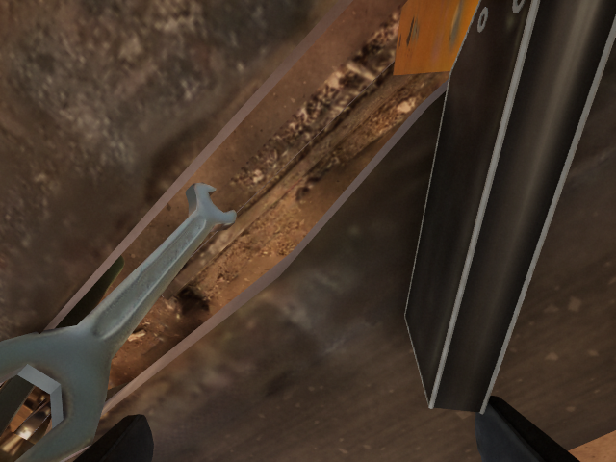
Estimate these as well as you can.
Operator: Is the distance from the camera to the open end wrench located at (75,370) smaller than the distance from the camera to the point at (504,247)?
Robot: Nope.
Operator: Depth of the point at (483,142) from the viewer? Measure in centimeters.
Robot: 6.8
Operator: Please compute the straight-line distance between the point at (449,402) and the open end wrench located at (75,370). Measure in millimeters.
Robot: 146
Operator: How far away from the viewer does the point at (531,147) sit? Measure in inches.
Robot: 2.4
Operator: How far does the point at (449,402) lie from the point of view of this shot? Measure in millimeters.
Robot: 88
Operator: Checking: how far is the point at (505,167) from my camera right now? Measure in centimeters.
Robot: 6.4
